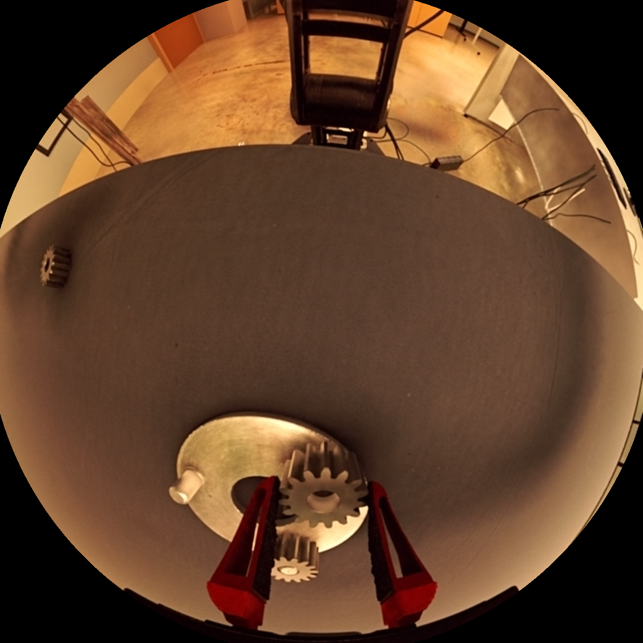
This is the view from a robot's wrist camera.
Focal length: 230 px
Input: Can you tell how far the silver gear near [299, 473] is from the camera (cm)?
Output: The depth is 8.9 cm.
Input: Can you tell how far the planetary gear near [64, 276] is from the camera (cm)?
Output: The depth is 12.5 cm.
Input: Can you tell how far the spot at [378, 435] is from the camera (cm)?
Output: The depth is 12.7 cm.
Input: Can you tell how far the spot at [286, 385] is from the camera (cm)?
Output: The depth is 12.8 cm.
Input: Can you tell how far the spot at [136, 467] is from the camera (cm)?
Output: The depth is 12.5 cm.
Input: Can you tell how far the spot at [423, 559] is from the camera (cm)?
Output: The depth is 12.3 cm.
